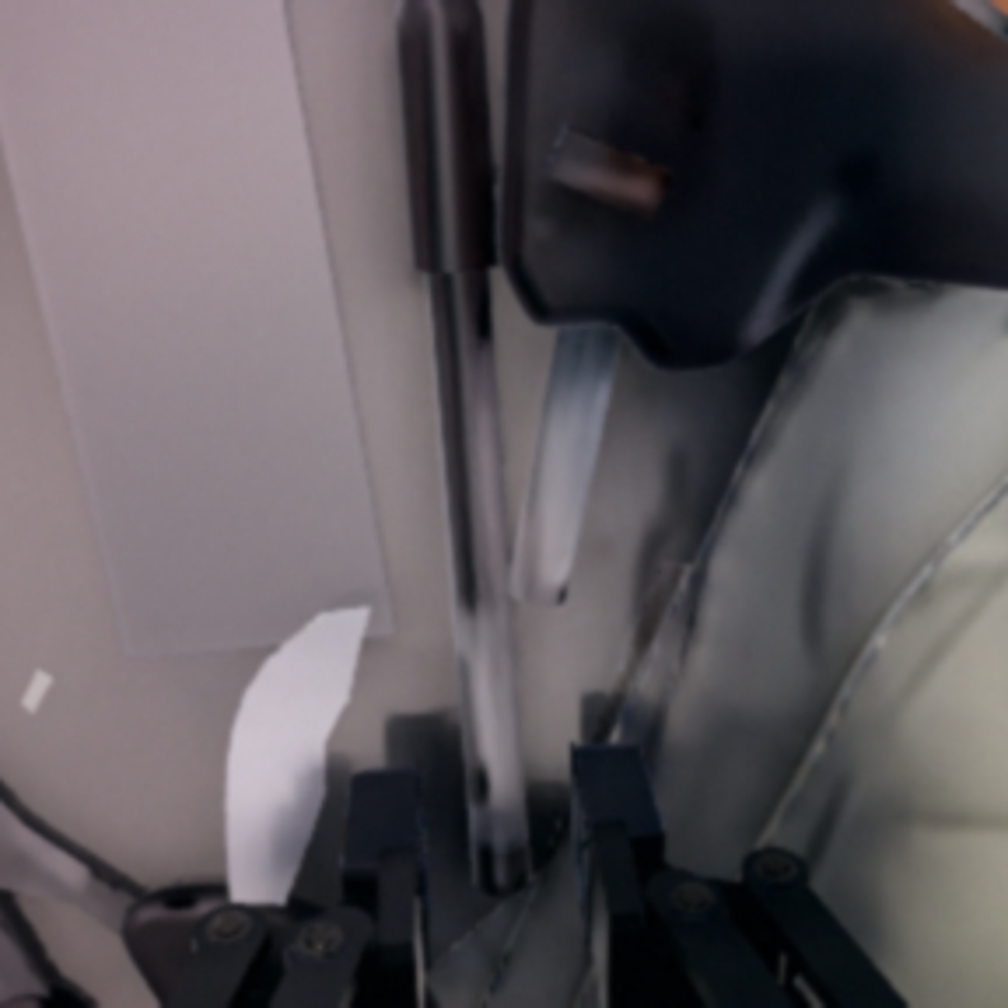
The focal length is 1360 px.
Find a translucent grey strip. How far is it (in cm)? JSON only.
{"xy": [194, 257], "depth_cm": 16.2}
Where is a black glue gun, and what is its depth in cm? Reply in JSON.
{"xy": [656, 162], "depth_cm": 15.3}
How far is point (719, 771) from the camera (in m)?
0.19
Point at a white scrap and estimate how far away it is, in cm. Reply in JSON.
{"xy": [274, 750], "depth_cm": 18.2}
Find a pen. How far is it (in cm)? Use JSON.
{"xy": [453, 155], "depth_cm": 15.6}
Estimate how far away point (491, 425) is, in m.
0.17
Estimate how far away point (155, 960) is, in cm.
18.4
